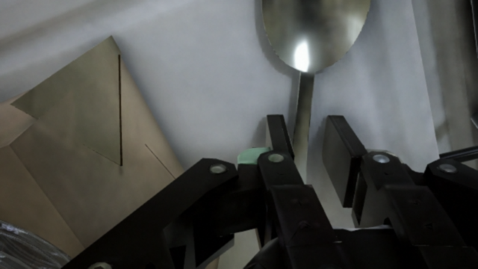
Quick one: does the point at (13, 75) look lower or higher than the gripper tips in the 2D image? The point at (13, 75) is higher in the 2D image.
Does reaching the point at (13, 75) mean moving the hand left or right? I'd say left.
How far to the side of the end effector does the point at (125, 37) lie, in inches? Estimate: 2.9 inches left.
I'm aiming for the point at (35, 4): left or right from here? Looks like left.
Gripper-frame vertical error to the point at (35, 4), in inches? Move 2.0 inches up.
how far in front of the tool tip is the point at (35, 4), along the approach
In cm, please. 1.5 centimetres from the fingertips.
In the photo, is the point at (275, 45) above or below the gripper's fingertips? The point at (275, 45) appears above the gripper's fingertips in the photo.
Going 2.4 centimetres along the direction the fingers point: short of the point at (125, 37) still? nope
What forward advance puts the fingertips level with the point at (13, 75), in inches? Estimated 0.7 inches.
